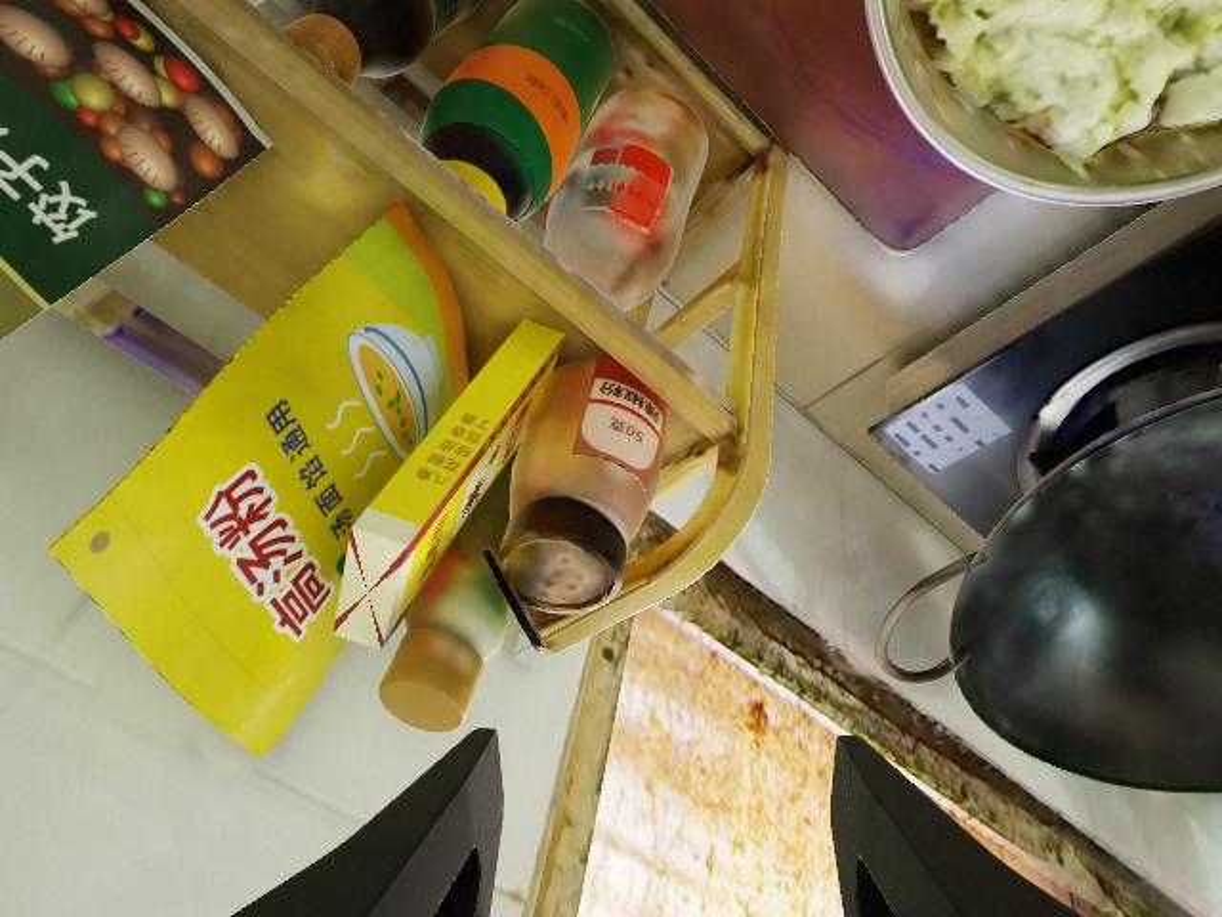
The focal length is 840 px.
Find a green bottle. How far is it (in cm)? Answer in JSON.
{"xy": [535, 56], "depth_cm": 47.1}
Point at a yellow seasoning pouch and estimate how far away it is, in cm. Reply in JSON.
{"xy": [291, 472], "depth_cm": 29.1}
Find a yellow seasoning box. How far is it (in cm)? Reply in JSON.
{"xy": [384, 558], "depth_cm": 28.1}
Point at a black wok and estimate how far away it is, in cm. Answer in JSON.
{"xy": [1119, 539], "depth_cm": 58.2}
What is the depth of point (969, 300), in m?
0.644
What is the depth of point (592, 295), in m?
0.339
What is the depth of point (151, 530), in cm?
24.2
